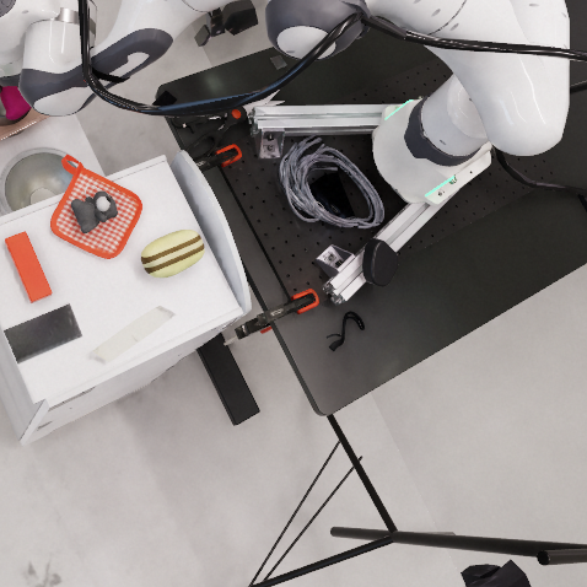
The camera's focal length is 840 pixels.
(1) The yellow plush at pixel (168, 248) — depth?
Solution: 1.11 metres.
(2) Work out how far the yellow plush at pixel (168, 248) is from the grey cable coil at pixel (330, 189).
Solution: 0.37 metres.
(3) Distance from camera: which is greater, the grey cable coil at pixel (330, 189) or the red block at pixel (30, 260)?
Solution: The grey cable coil.
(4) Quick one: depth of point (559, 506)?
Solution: 2.24 metres.
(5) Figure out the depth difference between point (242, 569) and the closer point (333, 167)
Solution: 0.52 metres.
